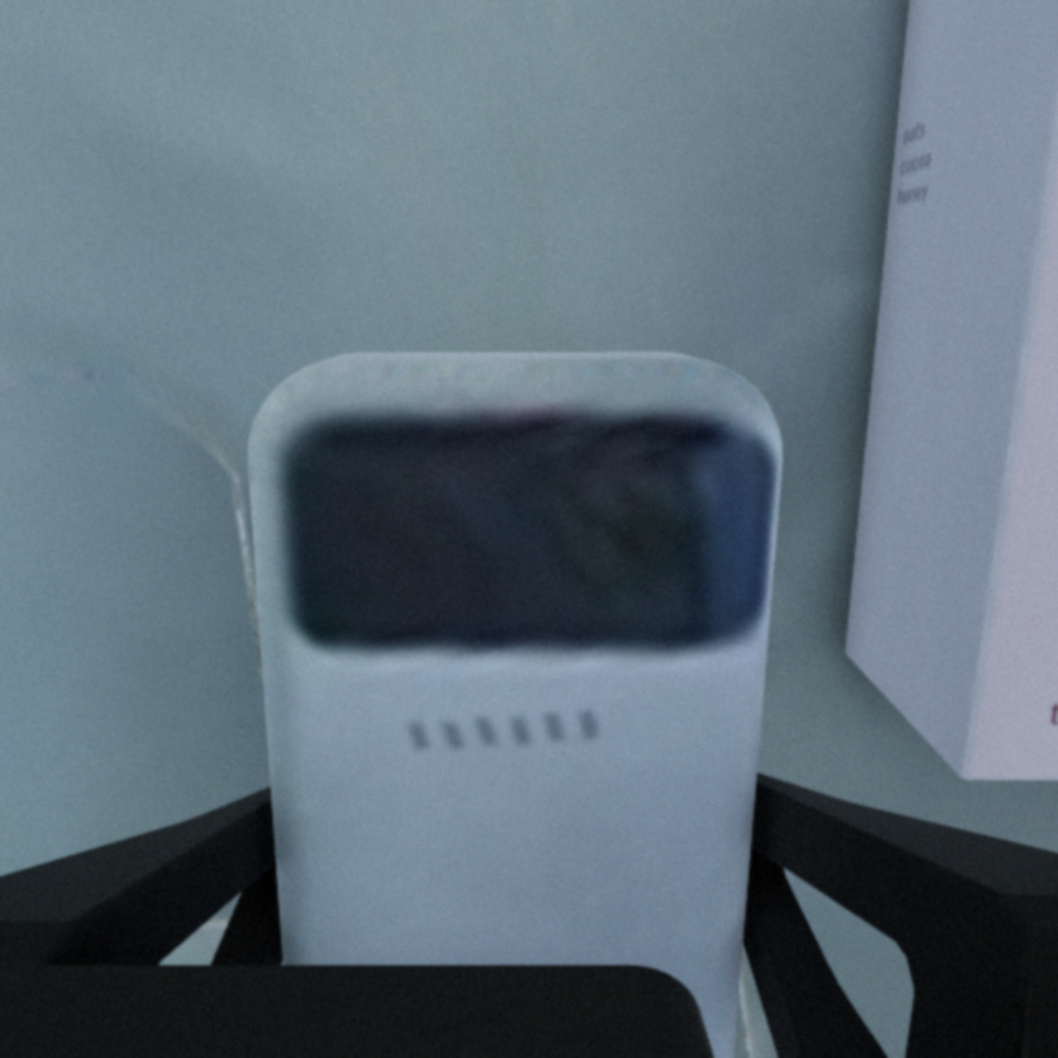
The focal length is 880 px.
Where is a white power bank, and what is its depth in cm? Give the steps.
Pixel: (506, 685)
Edge pixels: (263, 669), (762, 710)
Size in the image = sqrt((762 - 263)^2 + (710 - 669)^2) = 501 px
Actual size ≈ 6.8 cm
Distance = focal length * actual size / size in the image = 880 * 6.8 / 501 = 11.9 cm
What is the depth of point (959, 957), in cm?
7.8
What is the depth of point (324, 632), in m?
0.117
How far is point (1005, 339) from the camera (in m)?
0.163
